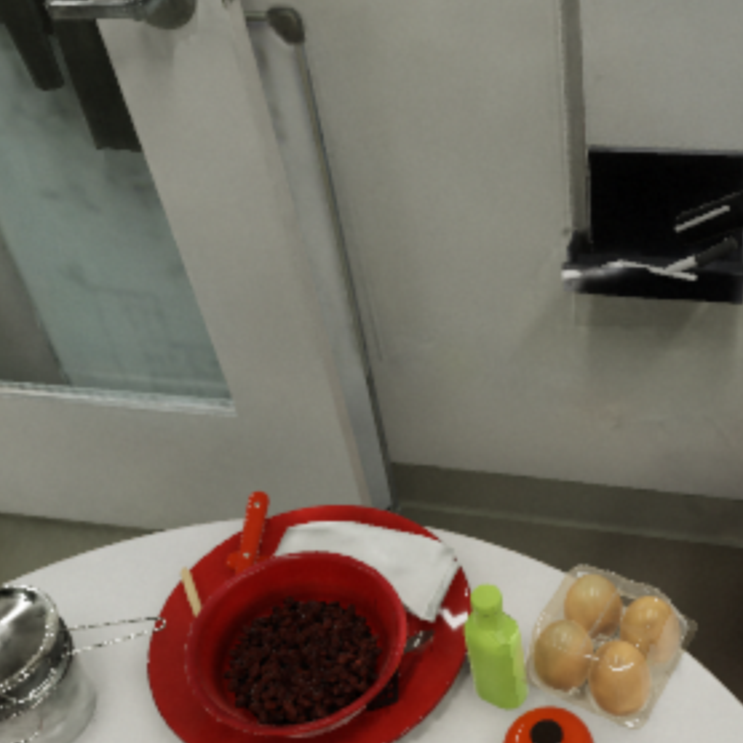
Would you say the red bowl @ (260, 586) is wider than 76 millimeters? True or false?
true
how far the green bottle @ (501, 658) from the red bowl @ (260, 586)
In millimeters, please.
213 millimeters
